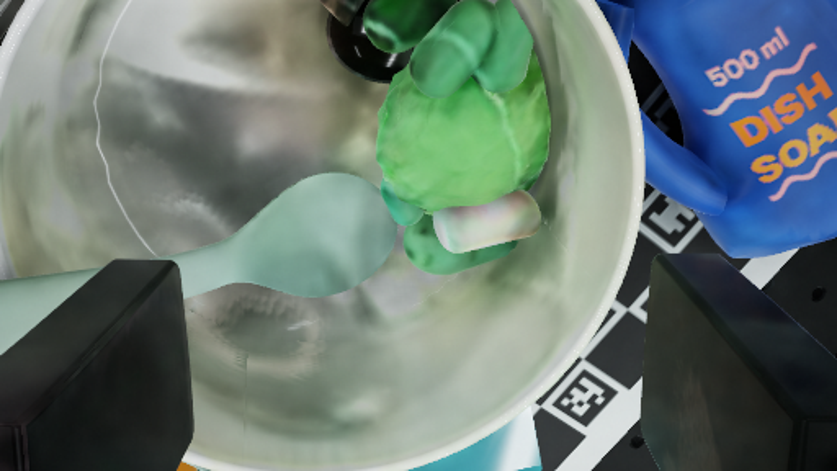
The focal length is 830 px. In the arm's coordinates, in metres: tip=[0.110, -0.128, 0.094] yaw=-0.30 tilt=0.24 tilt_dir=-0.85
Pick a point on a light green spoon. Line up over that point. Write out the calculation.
Light green spoon: pixel (308, 257)
Spot straight below the gripper: (317, 90)
Offset right in the image ≈ -0.005 m
Offset up in the image ≈ -0.040 m
Image right, in the arm's axes = (cos(yaw), sin(yaw)) = (cos(-0.30), sin(-0.30)) = (0.955, -0.296)
Image up, in the arm's axes = (-sin(yaw), cos(yaw)) = (0.296, 0.955)
Move = offset right · image right + offset up · image up = -0.005 · (0.955, -0.296) + (-0.040) · (0.296, 0.955) = (-0.017, -0.037) m
Target = tip + move = (0.110, -0.128) + (-0.017, -0.037) = (0.093, -0.165) m
Length of the move = √((-0.017)² + (-0.037)²) = 0.041 m
Already lined up (within 0.02 m)? 0.041 ≥ 0.02, so no
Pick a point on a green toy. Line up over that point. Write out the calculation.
Green toy: pixel (478, 95)
Spot straight below the gripper: (317, 90)
Offset right in the image ≈ 0.032 m
Offset up in the image ≈ 0.006 m
Image right, in the arm's axes = (cos(yaw), sin(yaw)) = (cos(-0.30), sin(-0.30)) = (0.955, -0.296)
Image up, in the arm's axes = (-sin(yaw), cos(yaw)) = (0.296, 0.955)
Move = offset right · image right + offset up · image up = 0.032 · (0.955, -0.296) + 0.006 · (0.296, 0.955) = (0.032, -0.004) m
Target = tip + move = (0.110, -0.128) + (0.032, -0.004) = (0.142, -0.132) m
Length of the move = √(0.032² + (-0.004)²) = 0.032 m
Already lined up (within 0.02 m)? 0.032 ≥ 0.02, so no
